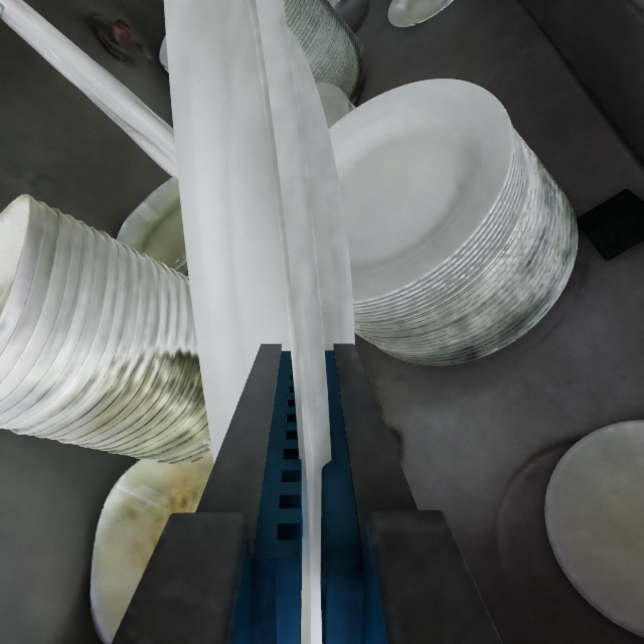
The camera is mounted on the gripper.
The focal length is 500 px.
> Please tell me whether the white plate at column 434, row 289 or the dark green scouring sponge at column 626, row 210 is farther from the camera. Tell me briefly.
The dark green scouring sponge is the farther one.
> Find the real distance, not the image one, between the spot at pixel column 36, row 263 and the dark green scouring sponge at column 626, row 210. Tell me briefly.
About 487 mm.
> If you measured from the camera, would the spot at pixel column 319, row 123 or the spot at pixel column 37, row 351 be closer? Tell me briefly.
The nearer one is the spot at pixel column 319, row 123.
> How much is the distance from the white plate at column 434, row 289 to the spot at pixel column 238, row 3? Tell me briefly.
Around 298 mm, point to point.
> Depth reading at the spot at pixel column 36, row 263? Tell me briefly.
Around 273 mm.
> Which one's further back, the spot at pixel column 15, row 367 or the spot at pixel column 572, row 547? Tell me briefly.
The spot at pixel column 572, row 547.
